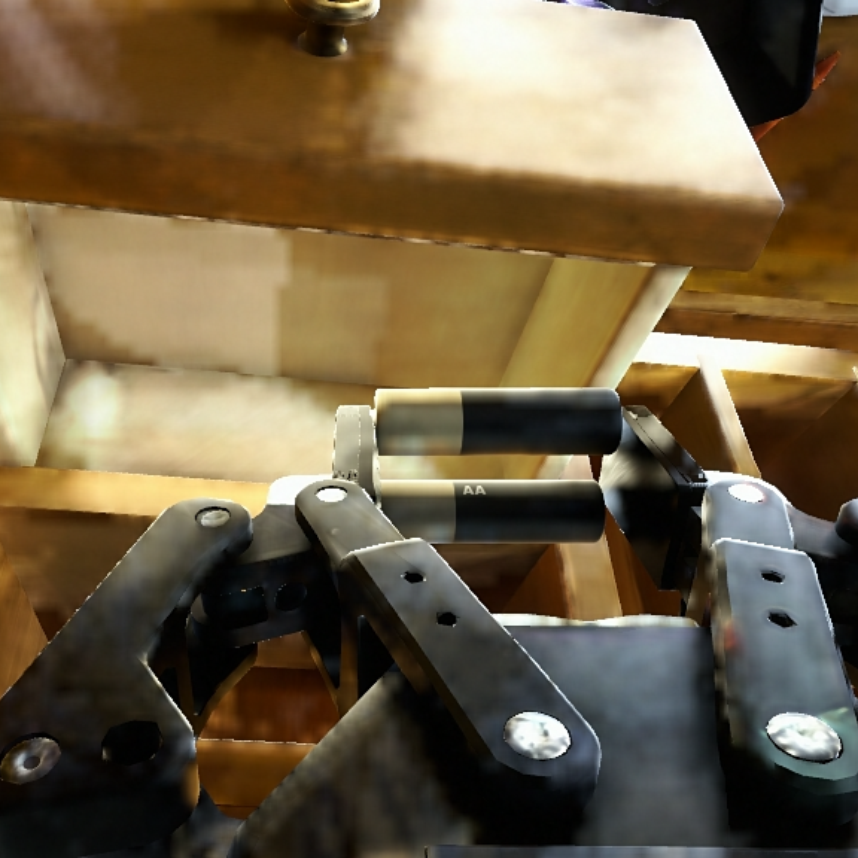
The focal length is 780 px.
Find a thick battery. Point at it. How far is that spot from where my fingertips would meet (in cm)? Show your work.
Where the fingertips would meet: at (484, 444), depth ≈ 17.3 cm
Thick battery: at (404, 499), depth ≈ 16.5 cm
Ahead = object depth − fingertip depth = 16.5 − 17.3 = -0.8 cm
Right of the fingertips ≈ -1.8 cm
Down from the fingertips ≈ 1.1 cm
Straight-line distance = √(ahead² + right² + down²) = √((-0.8)² + (-1.8)² + 1.1²) = 2.3 cm
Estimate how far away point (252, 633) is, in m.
0.12
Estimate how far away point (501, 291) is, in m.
0.27
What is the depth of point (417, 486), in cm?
16.7
